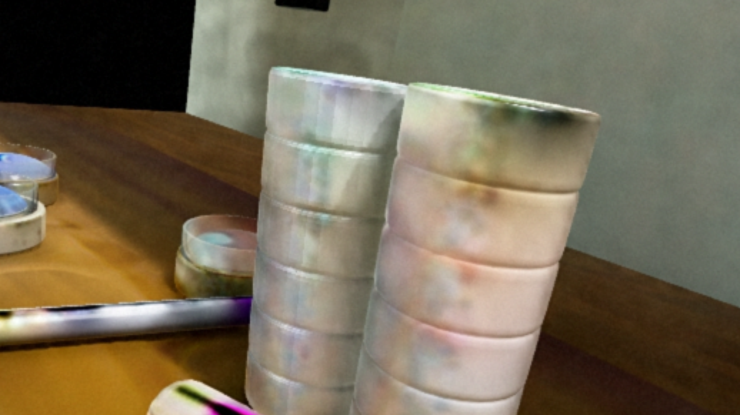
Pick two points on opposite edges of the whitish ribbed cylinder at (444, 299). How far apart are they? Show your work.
Real size ≈ 2.9 cm
Endpoints: (371, 287), (544, 317)
Size in pixels = √((544 - 371)² + (317 - 287)²) = 176 px
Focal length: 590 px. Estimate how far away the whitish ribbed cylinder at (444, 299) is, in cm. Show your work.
Depth = focal length × real size / size in pixels = 590 × 2.9 / 176 = 9.7 cm
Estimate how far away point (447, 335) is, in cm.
9.6
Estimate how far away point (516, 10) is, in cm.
36.3
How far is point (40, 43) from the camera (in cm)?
48.0
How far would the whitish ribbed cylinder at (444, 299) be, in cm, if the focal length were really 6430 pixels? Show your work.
Depth = focal length × real size / size in pixels = 6430 × 2.9 / 176 = 105.9 cm
